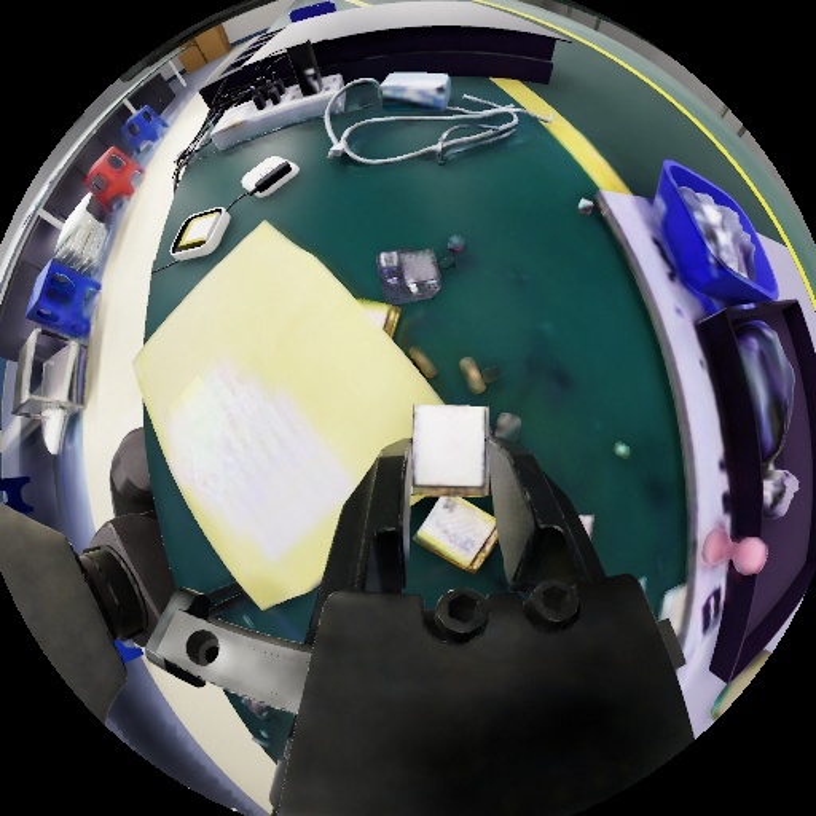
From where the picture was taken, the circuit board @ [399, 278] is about 15 centimeters away.
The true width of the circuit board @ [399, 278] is 3 centimeters.
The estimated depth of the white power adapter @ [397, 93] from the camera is 16 centimeters.
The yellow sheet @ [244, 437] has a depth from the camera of 14 centimeters.
